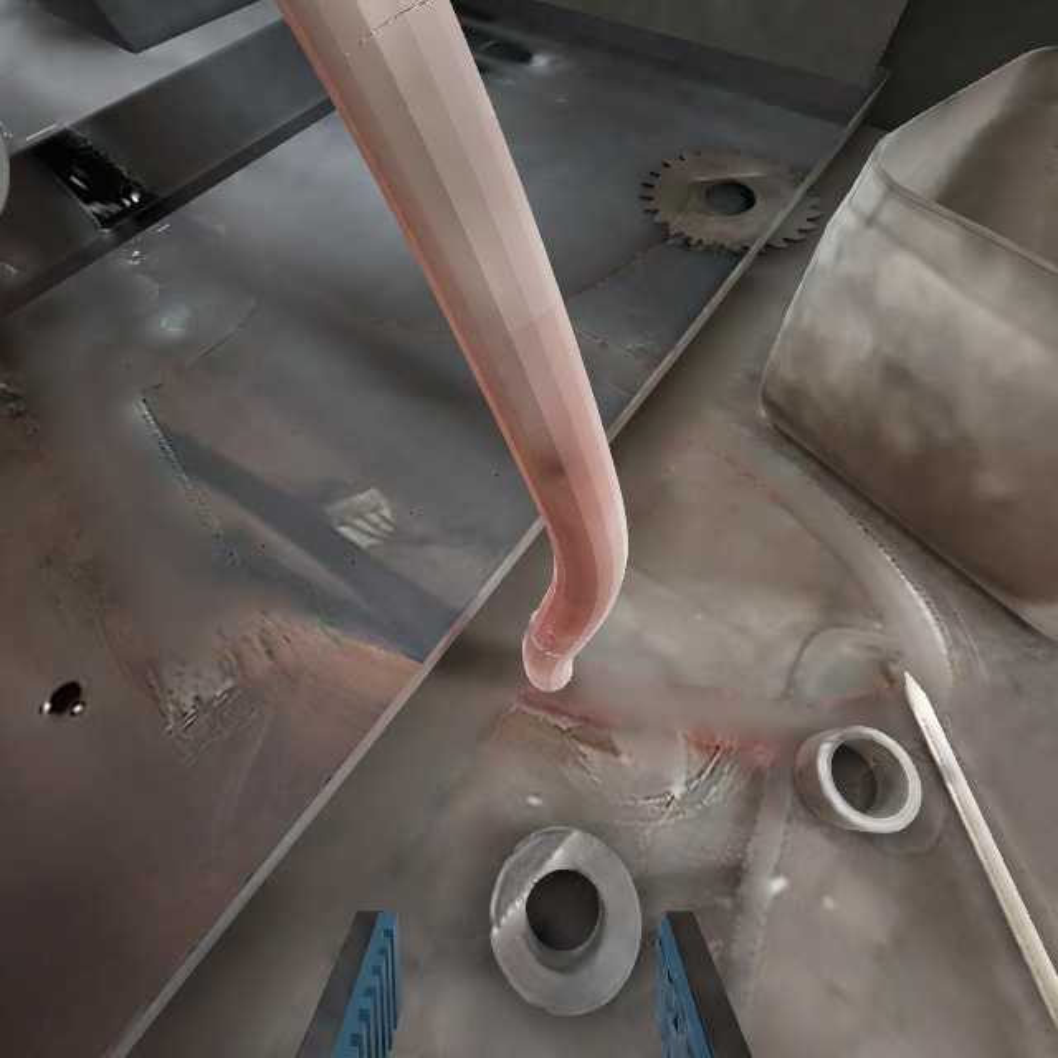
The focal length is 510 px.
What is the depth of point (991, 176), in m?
0.217
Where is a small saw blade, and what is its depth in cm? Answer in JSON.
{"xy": [681, 202], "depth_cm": 30.9}
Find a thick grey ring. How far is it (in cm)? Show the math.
Location: (604, 971)
Edges: (489, 921), (640, 921)
Size in the image = 640 - 489 = 151 px
Physical size ≈ 4.3 cm
Distance = focal length · physical size / size in the image = 510 · 4.3 / 151 = 14.5 cm
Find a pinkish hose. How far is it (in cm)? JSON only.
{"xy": [518, 339], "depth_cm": 7.1}
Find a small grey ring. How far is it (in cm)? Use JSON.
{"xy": [905, 804], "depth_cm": 15.7}
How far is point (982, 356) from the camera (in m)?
0.149
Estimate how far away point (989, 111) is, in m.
0.189
